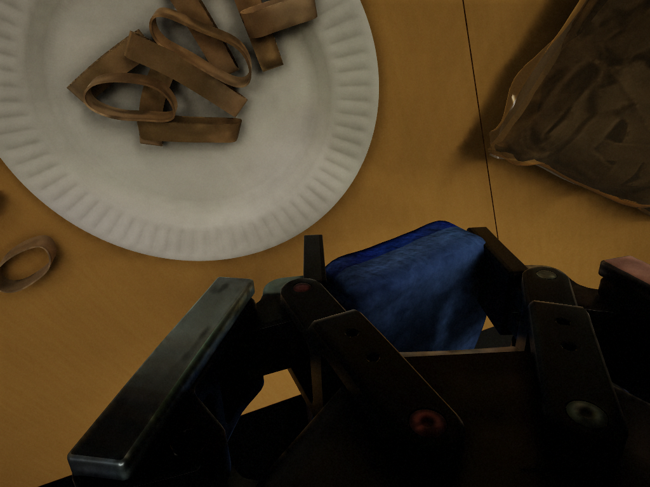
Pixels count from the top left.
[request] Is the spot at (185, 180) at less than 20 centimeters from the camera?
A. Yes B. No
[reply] B. No
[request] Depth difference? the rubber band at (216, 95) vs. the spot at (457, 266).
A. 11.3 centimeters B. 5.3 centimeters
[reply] A. 11.3 centimeters
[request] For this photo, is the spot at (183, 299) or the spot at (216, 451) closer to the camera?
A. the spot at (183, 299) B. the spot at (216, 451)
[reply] B. the spot at (216, 451)
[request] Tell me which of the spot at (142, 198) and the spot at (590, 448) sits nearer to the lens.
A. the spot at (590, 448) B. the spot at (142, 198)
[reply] A. the spot at (590, 448)
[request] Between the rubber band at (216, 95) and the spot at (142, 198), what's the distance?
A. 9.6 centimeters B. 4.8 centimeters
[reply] A. 9.6 centimeters
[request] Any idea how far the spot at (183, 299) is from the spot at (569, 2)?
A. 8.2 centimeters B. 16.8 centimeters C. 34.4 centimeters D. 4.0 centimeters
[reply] C. 34.4 centimeters
